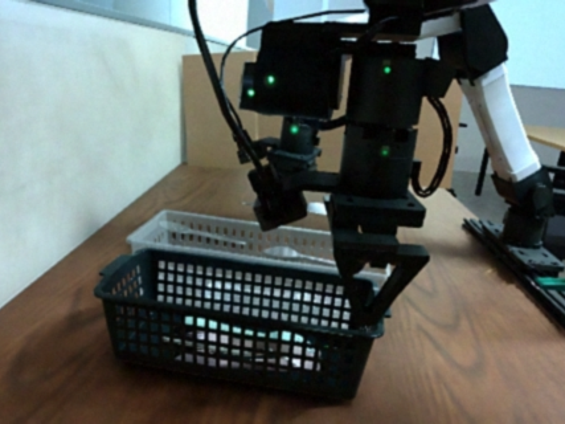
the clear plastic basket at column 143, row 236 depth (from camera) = 62 cm.
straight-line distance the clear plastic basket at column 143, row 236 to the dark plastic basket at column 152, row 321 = 19 cm.
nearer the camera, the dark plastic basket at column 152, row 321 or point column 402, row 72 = Point column 402, row 72.
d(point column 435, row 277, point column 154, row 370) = 49 cm.
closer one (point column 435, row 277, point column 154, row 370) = Point column 154, row 370.
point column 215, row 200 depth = 108 cm.
